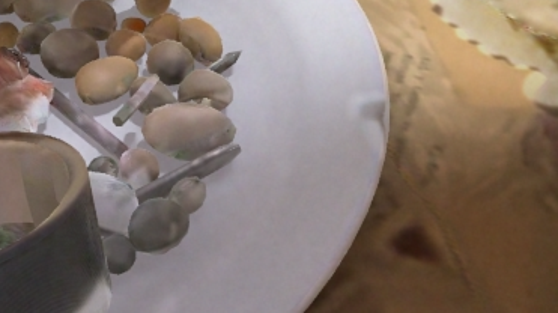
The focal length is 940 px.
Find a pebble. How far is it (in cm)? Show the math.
Pixel: (57, 47)
Opposite edges: (45, 68), (89, 34)
Span in pixels = sqrt((89 - 45)^2 + (68 - 34)^2) = 56 px
Physical span: about 1.2 cm
Depth = focal length * physical span / span in pixels = 940 * 1.2 / 56 = 20.1 cm
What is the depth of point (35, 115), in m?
0.19
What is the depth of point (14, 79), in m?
0.20
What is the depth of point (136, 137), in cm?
19.4
